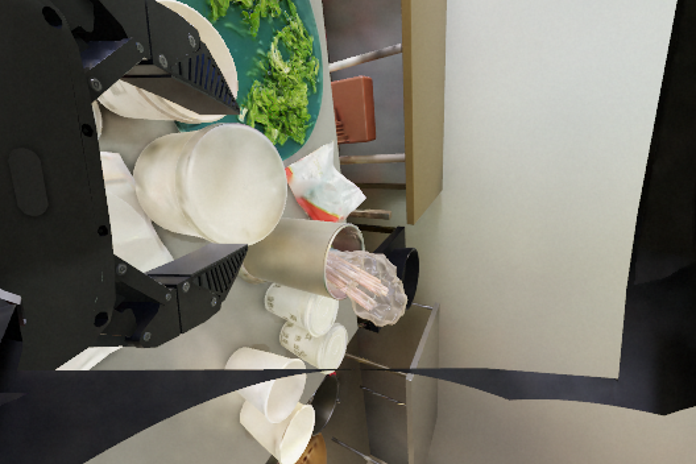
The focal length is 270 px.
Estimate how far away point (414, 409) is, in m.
1.59
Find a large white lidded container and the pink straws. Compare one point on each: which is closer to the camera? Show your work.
Large white lidded container: at (158, 195), depth ≈ 24.8 cm
Pink straws: at (389, 302), depth ≈ 31.3 cm
Comparison: 24.8 < 31.3
Closer to the camera: large white lidded container
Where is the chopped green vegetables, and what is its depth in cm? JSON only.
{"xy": [280, 119], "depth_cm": 41.2}
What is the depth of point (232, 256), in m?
0.17
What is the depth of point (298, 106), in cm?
41.5
